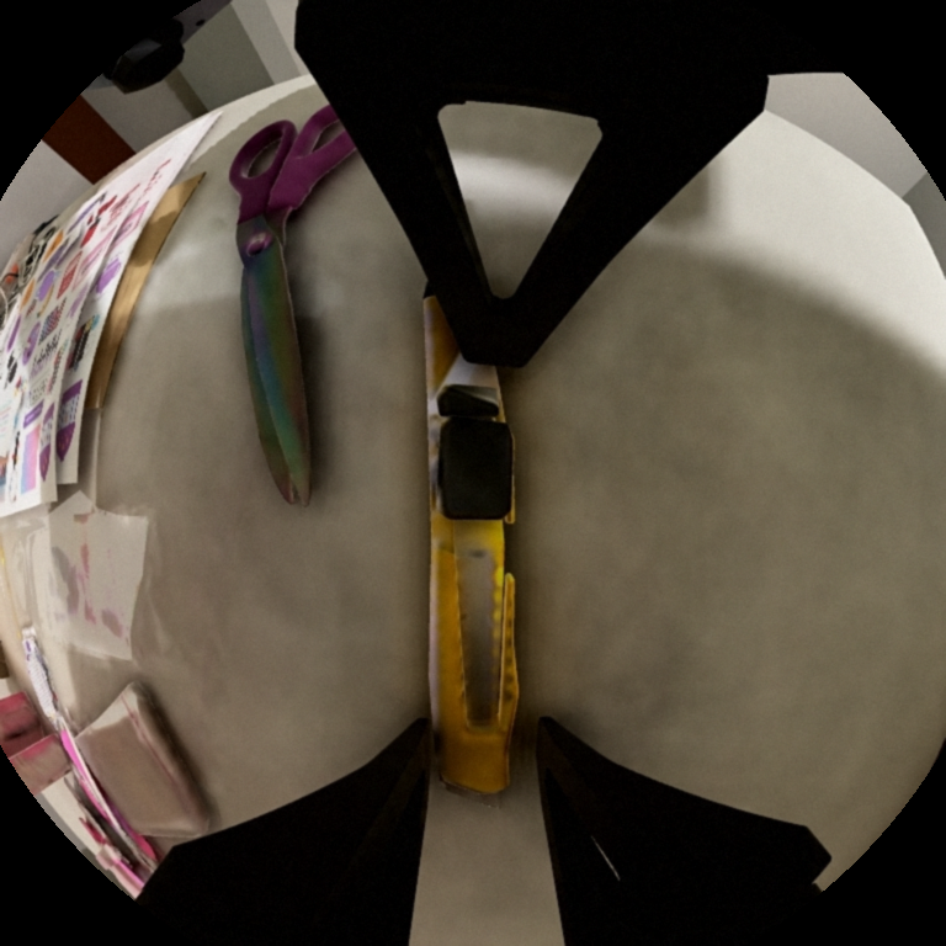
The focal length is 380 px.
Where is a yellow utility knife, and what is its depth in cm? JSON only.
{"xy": [476, 563], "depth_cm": 8.4}
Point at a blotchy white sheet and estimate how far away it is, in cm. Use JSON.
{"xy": [85, 548], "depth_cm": 10.3}
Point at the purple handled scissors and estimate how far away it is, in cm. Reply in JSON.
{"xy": [269, 197], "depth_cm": 10.8}
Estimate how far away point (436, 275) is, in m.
0.064
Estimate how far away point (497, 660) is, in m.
0.081
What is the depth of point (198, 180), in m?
0.128
